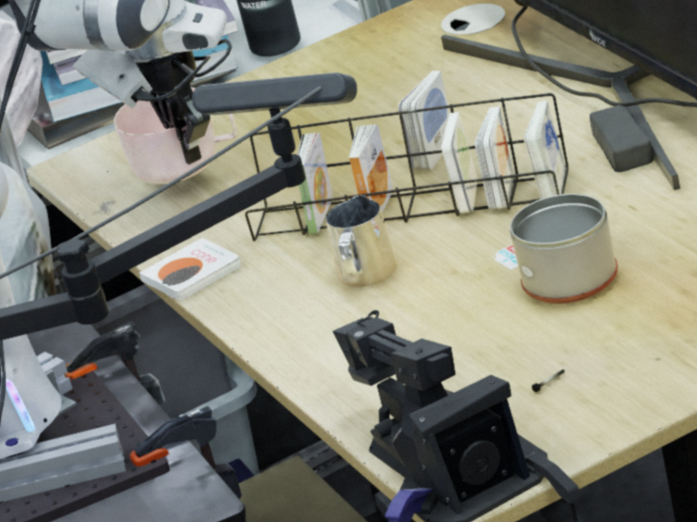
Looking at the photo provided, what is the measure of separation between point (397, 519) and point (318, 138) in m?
0.796

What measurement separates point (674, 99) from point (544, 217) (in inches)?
16.14

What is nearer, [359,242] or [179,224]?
[179,224]

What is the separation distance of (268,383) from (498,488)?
413 millimetres

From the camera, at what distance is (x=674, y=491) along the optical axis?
3364mm

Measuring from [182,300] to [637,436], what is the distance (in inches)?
28.44

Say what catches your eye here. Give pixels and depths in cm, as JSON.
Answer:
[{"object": "black drinking bottle", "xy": [271, 26], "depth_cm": 425.8}, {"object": "round metal container", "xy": [561, 251], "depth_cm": 335.4}, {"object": "black wire rack", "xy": [414, 193], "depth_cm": 370.7}, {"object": "dark grey block", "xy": [629, 137], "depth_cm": 365.0}]

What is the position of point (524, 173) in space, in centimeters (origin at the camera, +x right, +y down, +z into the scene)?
(21.7, -10.8, 358.2)

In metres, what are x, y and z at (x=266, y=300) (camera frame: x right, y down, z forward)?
(-0.101, 0.049, 3.561)

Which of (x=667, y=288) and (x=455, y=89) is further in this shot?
(x=455, y=89)

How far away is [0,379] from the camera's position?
327.2 centimetres

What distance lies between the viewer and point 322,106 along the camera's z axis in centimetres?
399.0

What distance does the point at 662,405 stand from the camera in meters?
3.167

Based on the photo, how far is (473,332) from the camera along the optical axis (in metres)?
3.388

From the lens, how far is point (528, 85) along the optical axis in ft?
12.821

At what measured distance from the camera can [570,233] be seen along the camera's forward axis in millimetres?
3467

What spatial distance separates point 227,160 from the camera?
12.840 ft
